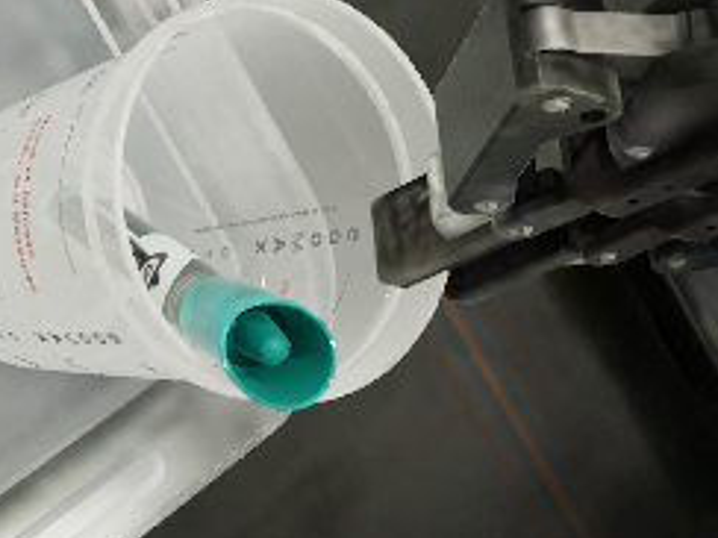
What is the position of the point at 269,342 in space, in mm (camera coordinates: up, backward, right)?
(-15, -415, -18)

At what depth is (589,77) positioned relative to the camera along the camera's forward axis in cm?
37.7

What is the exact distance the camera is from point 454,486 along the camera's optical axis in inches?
38.24

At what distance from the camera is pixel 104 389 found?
1.755 ft

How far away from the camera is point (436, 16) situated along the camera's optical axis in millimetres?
1001

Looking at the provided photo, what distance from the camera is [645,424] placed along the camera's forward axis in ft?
3.42

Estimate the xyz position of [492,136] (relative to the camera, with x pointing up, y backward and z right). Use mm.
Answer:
(26, -389, 26)

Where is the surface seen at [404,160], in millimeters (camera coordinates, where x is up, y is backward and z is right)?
(26, -475, 11)

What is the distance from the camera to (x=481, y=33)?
0.39 meters

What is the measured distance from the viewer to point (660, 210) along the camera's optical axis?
439 mm

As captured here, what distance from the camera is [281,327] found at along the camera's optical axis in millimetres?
428

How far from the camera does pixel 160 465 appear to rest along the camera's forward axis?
1.745ft
